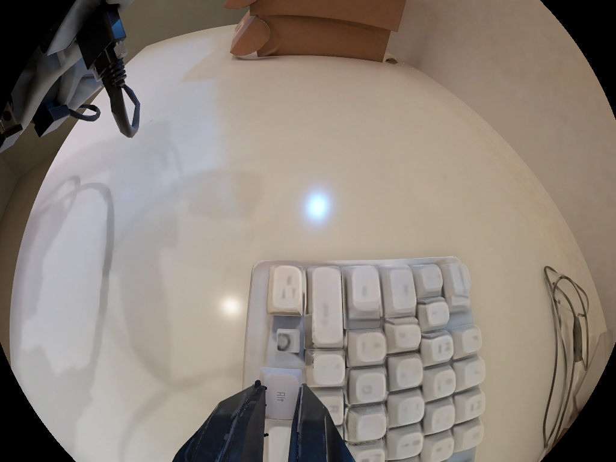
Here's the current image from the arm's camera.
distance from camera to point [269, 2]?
roughly 0.225 m

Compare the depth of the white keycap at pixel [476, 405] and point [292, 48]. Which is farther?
point [292, 48]

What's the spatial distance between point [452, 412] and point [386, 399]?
roughly 0.037 m

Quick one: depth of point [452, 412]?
roughly 0.067 m

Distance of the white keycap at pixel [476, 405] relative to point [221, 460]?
roughly 0.118 m

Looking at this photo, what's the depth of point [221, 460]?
roughly 0.028 m

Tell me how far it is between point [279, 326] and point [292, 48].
roughly 0.433 m

